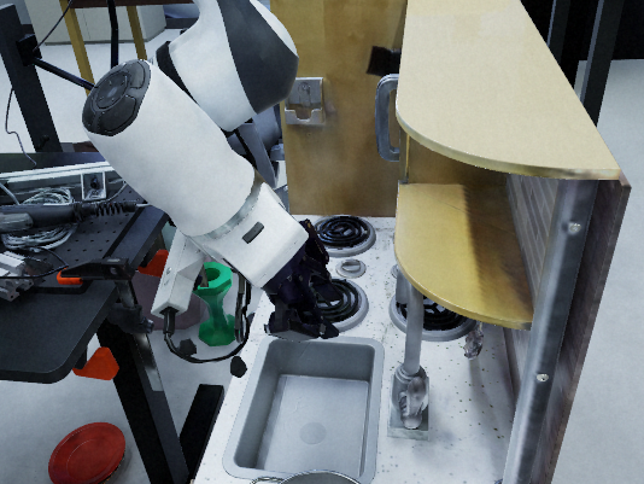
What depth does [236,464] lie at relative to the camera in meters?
0.717

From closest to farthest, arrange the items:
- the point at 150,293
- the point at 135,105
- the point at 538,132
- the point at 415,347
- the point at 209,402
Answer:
1. the point at 135,105
2. the point at 538,132
3. the point at 415,347
4. the point at 209,402
5. the point at 150,293

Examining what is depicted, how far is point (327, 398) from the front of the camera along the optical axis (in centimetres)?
86.8

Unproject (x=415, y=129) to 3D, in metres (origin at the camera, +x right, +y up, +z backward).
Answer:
(0.075, 0.090, -0.468)

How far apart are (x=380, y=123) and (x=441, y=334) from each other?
326 mm

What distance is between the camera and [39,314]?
2.448 feet

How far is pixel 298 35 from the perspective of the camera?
0.987 metres

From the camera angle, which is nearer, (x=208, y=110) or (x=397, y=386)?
(x=208, y=110)

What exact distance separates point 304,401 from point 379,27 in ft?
2.008

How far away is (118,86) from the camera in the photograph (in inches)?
16.95

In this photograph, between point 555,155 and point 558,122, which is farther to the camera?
point 558,122

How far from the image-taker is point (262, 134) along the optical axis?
181.4cm

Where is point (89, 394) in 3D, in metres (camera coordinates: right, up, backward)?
(-0.637, -0.417, -1.564)

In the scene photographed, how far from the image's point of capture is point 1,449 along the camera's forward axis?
1.424 metres

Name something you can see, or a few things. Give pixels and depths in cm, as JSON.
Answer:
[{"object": "tap spout", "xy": [413, 321], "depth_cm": 66.8}, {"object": "grey cable", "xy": [28, 239], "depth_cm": 85.6}, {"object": "grey door handle", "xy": [380, 98], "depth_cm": 72.7}, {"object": "red disc", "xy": [86, 449], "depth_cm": 138.1}]

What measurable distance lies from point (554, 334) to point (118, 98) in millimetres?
402

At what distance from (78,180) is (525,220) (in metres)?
0.736

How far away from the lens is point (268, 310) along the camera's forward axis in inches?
37.09
